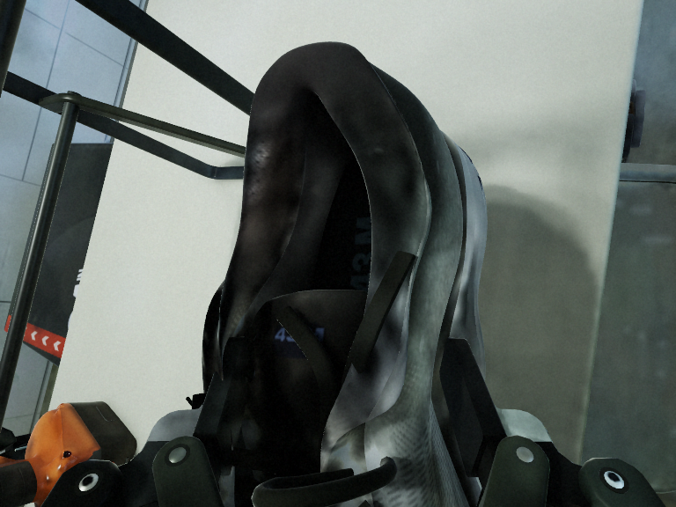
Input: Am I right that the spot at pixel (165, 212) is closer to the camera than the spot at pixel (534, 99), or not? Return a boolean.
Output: false
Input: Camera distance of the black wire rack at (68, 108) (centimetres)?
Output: around 27.9 centimetres
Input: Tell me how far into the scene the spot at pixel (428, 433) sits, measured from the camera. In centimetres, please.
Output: around 11.4 centimetres
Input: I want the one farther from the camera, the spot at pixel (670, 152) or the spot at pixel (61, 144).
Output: the spot at pixel (670, 152)
